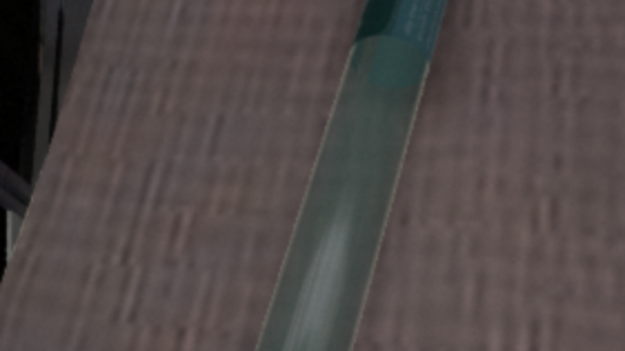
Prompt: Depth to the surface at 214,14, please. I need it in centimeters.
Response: 25.3 centimetres

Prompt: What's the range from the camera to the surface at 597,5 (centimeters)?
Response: 24.0 centimetres

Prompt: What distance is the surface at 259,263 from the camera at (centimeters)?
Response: 20.4 centimetres

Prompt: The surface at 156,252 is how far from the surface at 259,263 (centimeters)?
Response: 3.8 centimetres

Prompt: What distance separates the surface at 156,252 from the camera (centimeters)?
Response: 20.8 centimetres

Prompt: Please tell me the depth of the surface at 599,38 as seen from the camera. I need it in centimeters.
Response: 23.4 centimetres

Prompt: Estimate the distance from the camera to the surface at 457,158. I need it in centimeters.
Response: 21.6 centimetres

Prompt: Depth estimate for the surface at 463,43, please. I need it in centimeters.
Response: 23.7 centimetres

